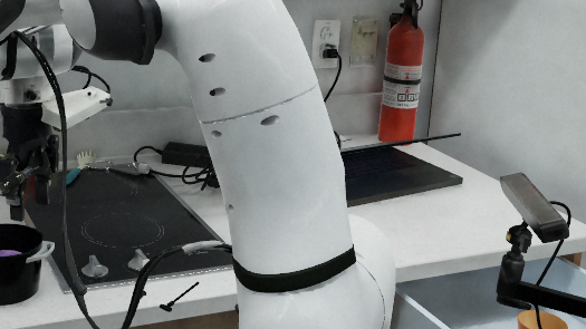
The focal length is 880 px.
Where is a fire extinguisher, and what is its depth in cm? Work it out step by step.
Location: (412, 40)
Edges: (385, 63), (421, 66)
Apparent size = √((421 − 385)² + (66 − 63)²) = 36 px
Real size ≈ 8.2 cm
Depth = focal length × real size ÷ apparent size = 880 × 8.2 ÷ 36 = 200.4 cm
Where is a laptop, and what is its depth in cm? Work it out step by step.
Location: (370, 171)
Edges: (399, 140), (407, 195)
Apparent size = √((407 − 399)² + (195 − 140)²) = 56 px
Real size ≈ 11.1 cm
Depth = focal length × real size ÷ apparent size = 880 × 11.1 ÷ 56 = 174.4 cm
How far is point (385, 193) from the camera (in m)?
1.708
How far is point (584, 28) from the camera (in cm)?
171.2
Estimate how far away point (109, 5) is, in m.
0.752
